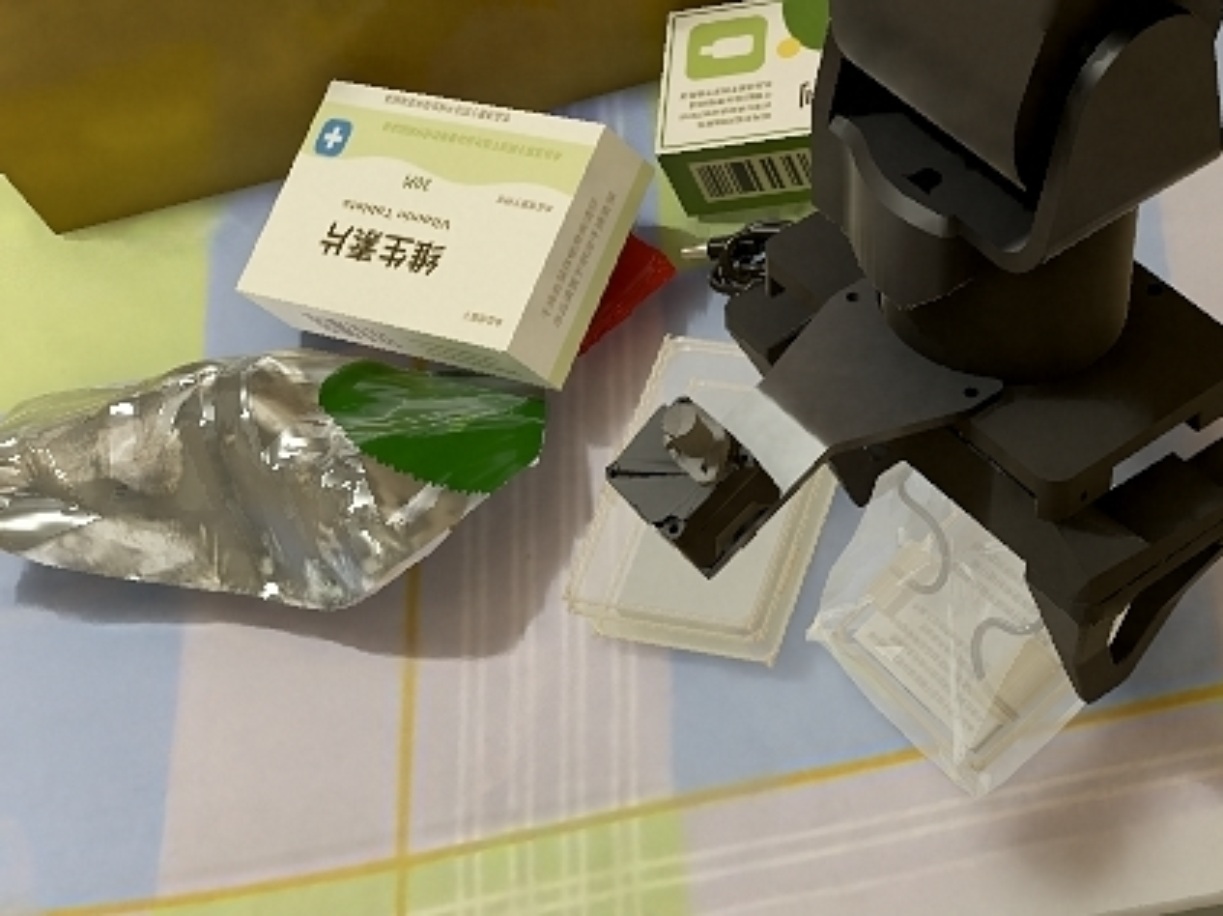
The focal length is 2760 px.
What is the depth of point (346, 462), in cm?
73.5
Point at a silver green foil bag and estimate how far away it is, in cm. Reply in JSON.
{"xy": [244, 505], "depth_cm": 75.3}
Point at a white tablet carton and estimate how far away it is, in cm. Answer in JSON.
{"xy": [465, 224], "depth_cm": 77.2}
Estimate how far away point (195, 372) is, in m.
0.758
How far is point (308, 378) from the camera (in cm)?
75.9
